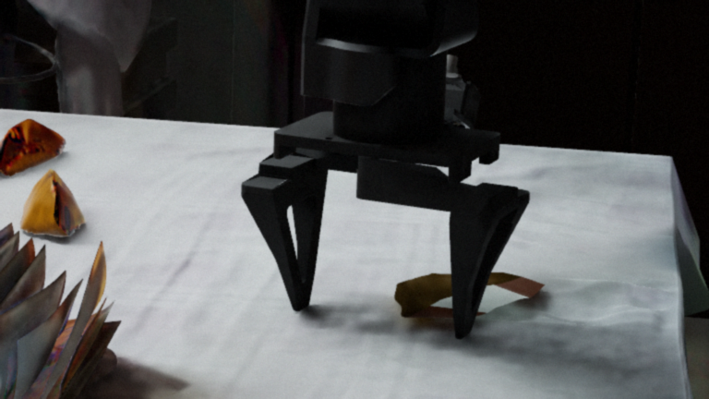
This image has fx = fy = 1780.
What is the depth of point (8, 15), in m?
1.905
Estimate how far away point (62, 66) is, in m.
1.757
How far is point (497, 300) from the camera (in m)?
0.952
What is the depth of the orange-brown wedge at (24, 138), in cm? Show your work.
Real size ≈ 3.2 cm
Edges: (18, 123), (36, 165)
Size in the image = √((36 - 18)² + (165 - 123)²) = 46 px
Distance = focal length × real size / size in the image = 1780 × 3.2 / 46 = 123.8 cm
